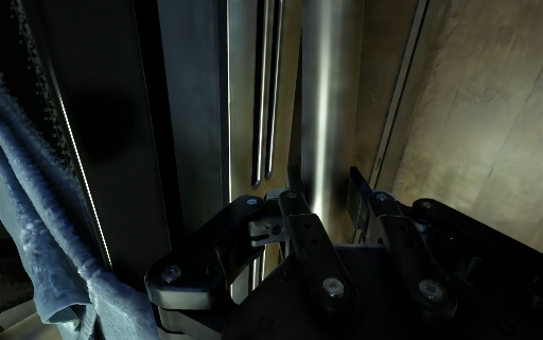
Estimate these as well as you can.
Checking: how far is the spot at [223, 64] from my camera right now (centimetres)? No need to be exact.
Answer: about 13 cm
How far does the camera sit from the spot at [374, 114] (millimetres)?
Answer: about 453 mm
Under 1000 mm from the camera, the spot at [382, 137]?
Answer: yes
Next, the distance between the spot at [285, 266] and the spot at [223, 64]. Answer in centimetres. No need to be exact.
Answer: about 10 cm
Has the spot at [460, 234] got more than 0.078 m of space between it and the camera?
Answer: yes
